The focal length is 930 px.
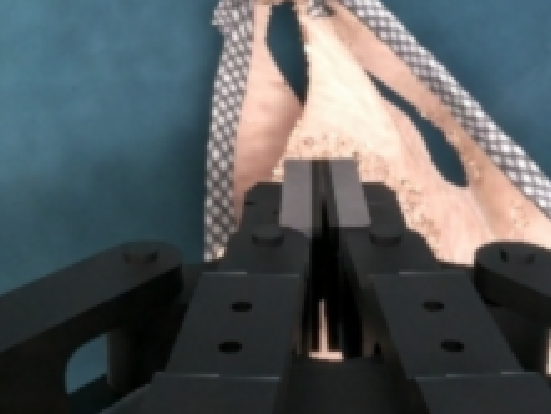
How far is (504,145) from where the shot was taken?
23.1cm

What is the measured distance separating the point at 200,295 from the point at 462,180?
0.146 m

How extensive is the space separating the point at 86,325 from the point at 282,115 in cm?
13.3

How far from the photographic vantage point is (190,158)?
24.6 cm

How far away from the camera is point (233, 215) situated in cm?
22.8

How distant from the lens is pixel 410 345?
9.9 centimetres

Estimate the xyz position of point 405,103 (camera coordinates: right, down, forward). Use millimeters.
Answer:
(35, -28, 247)

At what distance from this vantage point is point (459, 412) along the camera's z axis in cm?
8.4

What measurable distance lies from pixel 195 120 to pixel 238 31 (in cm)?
2.6

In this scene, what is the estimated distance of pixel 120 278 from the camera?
126mm

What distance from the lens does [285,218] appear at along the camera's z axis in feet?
0.485

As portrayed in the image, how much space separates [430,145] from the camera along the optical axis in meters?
0.245

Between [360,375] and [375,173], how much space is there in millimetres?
122

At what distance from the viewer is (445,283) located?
0.370ft

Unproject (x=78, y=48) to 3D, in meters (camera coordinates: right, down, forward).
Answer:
(-0.054, -0.043, 0.251)

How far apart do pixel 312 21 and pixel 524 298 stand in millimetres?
132

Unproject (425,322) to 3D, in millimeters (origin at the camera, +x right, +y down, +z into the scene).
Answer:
(17, 13, 104)

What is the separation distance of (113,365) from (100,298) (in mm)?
17
